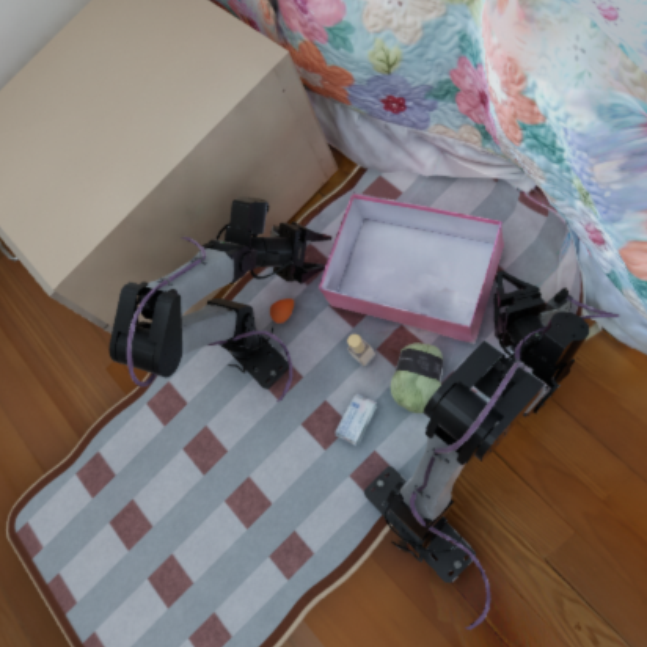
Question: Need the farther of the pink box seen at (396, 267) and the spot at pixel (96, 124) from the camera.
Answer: the pink box seen at (396, 267)

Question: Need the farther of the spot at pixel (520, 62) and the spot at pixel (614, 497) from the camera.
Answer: the spot at pixel (614, 497)

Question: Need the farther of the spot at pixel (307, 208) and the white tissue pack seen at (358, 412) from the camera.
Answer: the spot at pixel (307, 208)

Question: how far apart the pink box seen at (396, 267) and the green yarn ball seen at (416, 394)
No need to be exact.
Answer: 11 inches

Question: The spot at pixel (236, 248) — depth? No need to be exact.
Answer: 45 inches

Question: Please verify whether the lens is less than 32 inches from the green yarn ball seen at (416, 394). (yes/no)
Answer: no

